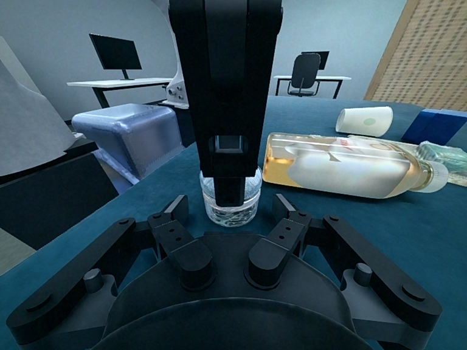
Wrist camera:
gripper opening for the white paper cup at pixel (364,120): 2.3 inches
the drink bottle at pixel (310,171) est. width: 2.6 inches
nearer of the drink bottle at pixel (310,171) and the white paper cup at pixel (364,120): the drink bottle
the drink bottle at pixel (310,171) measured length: 6.9 inches
